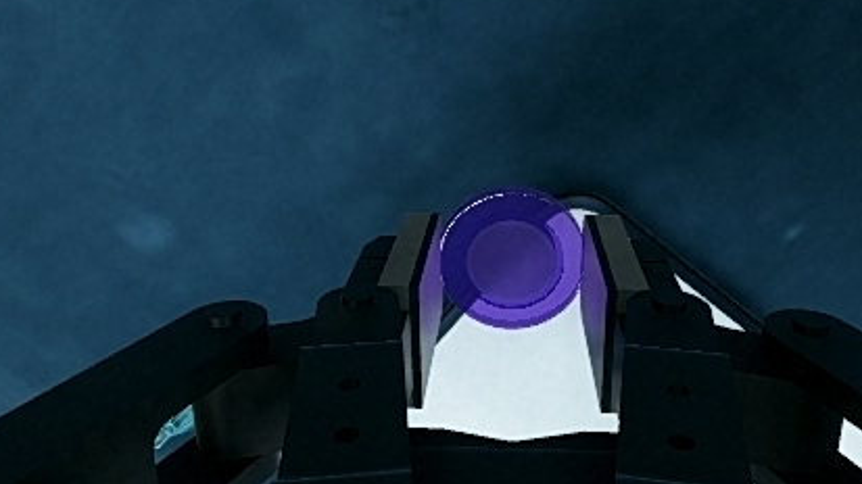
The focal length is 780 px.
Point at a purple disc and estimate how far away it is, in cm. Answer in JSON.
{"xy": [508, 230], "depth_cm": 15.3}
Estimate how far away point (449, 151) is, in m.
0.207
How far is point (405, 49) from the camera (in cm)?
19.9
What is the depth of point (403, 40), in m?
0.199
